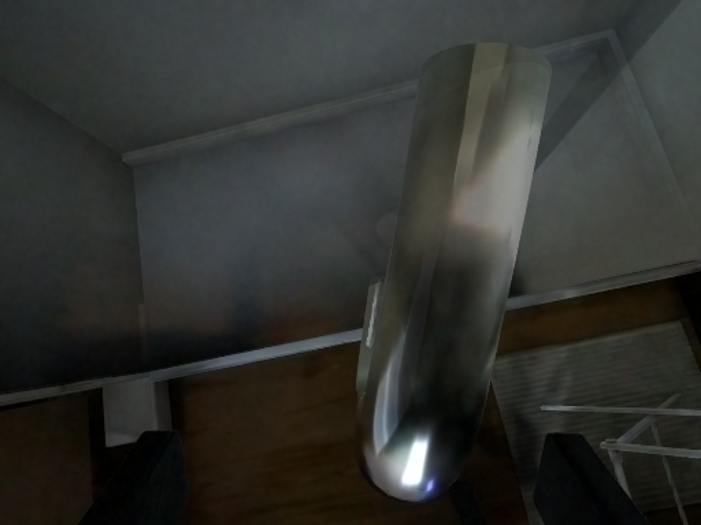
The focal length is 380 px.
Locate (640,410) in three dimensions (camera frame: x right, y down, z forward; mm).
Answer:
(679, 348, 880)

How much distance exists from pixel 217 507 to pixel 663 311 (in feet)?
4.702

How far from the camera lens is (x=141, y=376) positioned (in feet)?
3.519

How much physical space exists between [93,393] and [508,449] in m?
1.310

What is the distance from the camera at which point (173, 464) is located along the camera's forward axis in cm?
7.8

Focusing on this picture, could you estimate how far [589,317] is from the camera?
1.102 meters

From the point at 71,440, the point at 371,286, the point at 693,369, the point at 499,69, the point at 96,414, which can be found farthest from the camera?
the point at 96,414

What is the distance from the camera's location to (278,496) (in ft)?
3.647

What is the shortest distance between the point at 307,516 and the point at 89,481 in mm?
698

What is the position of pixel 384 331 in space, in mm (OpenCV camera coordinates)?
(6, 12, 63)

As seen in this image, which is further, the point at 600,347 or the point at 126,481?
the point at 600,347

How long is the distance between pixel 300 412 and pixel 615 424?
89.0cm

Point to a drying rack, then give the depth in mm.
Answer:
(614, 449), 714 mm

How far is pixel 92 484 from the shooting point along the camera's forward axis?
1.183m

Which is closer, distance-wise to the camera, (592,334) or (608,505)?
(608,505)

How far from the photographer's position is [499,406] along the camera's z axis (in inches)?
42.64

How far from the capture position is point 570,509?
0.071m

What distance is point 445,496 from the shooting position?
41.71 inches
